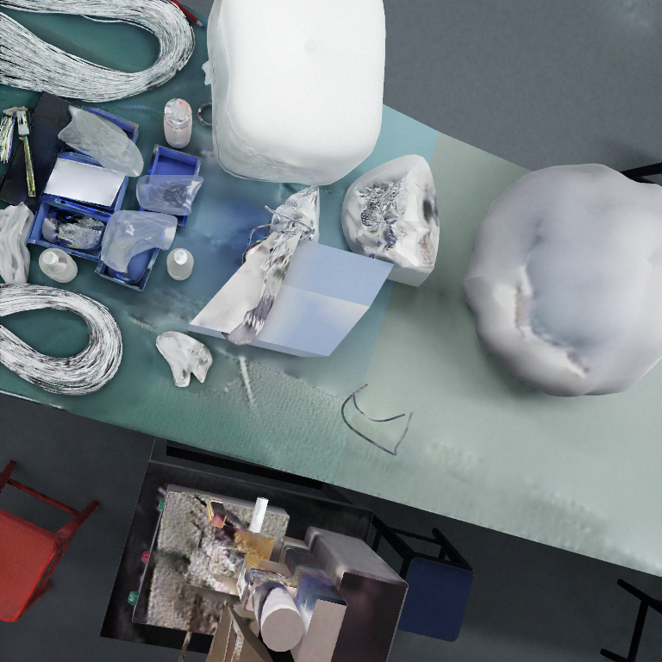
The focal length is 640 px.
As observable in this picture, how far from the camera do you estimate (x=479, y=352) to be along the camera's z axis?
1970 mm

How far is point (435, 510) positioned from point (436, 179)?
1.000 meters

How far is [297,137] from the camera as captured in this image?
4.771 ft

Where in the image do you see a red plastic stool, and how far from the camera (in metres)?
[27, 566], 1.895 metres

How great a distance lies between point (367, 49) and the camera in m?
1.470

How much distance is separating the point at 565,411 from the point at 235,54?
142.7 centimetres

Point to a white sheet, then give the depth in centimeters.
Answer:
[74, 172], 164.8 centimeters

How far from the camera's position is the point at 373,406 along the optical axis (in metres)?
1.882

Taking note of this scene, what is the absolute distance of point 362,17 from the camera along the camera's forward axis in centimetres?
146.5

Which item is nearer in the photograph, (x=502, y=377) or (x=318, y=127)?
(x=318, y=127)

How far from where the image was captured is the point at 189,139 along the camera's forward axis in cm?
174.9

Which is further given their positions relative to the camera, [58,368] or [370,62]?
[58,368]

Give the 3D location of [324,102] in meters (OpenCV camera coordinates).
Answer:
(-0.015, -0.515, 1.443)

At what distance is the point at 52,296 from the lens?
1.659m

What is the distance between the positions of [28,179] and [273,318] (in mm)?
758

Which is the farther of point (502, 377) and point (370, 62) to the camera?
point (502, 377)

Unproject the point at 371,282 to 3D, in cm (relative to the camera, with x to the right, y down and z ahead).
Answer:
(10.3, -12.3, 162.0)

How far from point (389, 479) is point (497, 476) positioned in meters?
0.351

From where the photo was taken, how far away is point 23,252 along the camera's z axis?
163.4 centimetres
